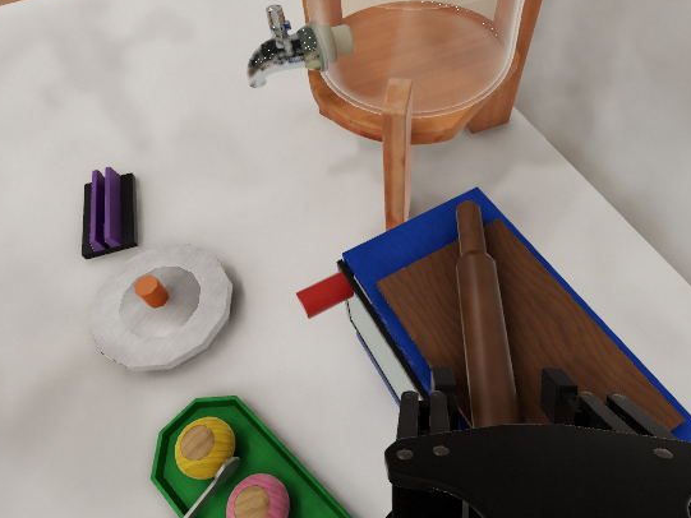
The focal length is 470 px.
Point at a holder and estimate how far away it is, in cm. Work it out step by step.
Pixel: (118, 206)
Edges: (83, 213), (136, 213)
Size in the image = 136 - 83 = 53 px
True size ≈ 4.9 cm
Depth = focal length · true size / size in the image = 470 · 4.9 / 53 = 43.5 cm
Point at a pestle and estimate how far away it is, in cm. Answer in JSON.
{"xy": [488, 383], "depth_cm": 19.0}
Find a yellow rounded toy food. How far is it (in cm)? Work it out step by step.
Pixel: (206, 454)
Edges: (184, 430), (223, 464)
Size in the image = √((223 - 184)² + (464 - 430)²) = 52 px
True size ≈ 3.2 cm
Depth = focal length · true size / size in the image = 470 · 3.2 / 52 = 28.9 cm
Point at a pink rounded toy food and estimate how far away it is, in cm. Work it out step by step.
Pixel: (267, 505)
Edges: (226, 508), (289, 508)
Size in the image = 289 - 226 = 63 px
True size ≈ 3.6 cm
Depth = focal length · true size / size in the image = 470 · 3.6 / 63 = 26.9 cm
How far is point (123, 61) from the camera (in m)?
0.555
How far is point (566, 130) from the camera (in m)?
0.437
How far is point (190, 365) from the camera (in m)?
0.345
